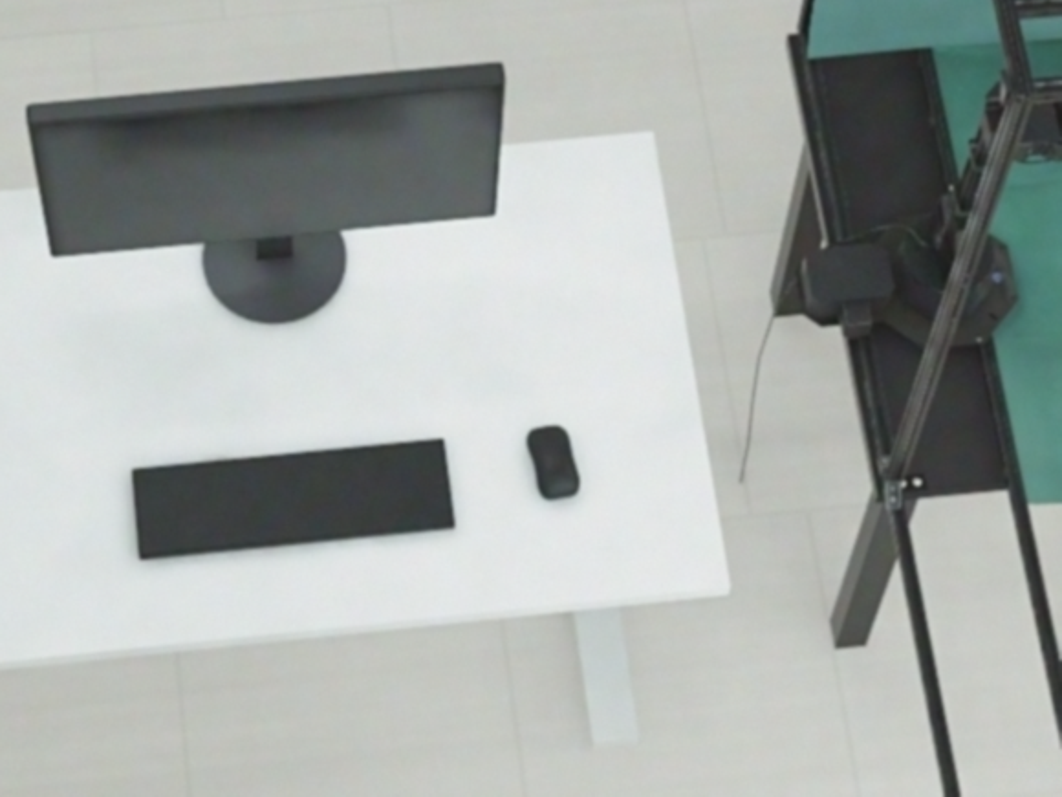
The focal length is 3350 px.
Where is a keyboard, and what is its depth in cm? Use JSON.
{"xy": [422, 482], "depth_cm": 444.8}
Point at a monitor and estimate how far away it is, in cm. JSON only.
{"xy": [277, 206], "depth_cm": 440.0}
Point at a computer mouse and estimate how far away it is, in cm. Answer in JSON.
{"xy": [553, 449], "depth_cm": 445.5}
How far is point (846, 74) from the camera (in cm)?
475.3
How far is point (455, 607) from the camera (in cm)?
438.9
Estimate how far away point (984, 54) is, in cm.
477.3
